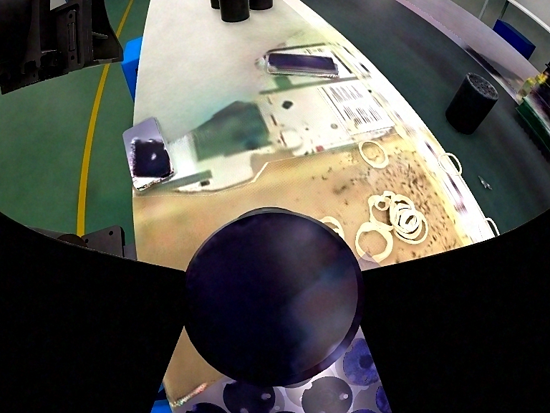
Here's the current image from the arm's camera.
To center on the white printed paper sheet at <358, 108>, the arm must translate right.
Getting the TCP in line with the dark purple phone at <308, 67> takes 0.059 meters to the right and 0.105 meters up.
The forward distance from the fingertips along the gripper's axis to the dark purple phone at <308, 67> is 0.406 meters.
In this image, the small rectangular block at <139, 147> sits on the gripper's left.
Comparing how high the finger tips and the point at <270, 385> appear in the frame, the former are higher.
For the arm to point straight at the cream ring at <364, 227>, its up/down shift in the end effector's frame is 0.080 meters down.
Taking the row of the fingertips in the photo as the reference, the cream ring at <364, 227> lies above it.
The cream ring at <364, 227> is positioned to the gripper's right.
